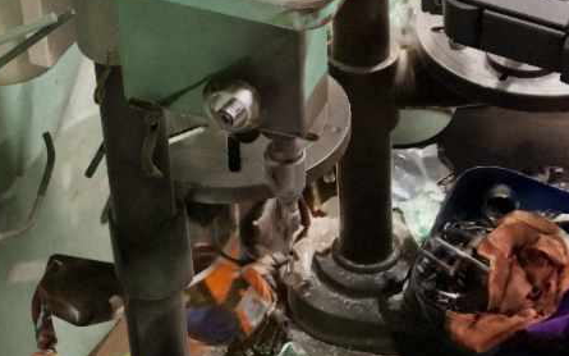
**What is the true 3D distance from the orange-brown rag at [523, 284] to the grey round drill table at [221, 179]? Measure in m. No need to be exact. Number only.**
0.6

**From where this photo was taken, how far away is the grey round drill table at [221, 179]? Measure in m. No need to be exact. Number only.**
1.9

**Looking at this photo, what's the depth of the orange-brown rag at [523, 284]? Measure in m. No need to be exact. Number only.**
2.3

**what is distance of the surface at [311, 250] to the camera
Measure in m. No need to be exact. Number only.**
2.5

**Check if the surface at [491, 199] is closer to camera than the surface at [542, 82].**
no

**Determine the distance from the surface at [223, 96] to the surface at [542, 82]. Measure in m. No need to be exact. Number only.**
0.6

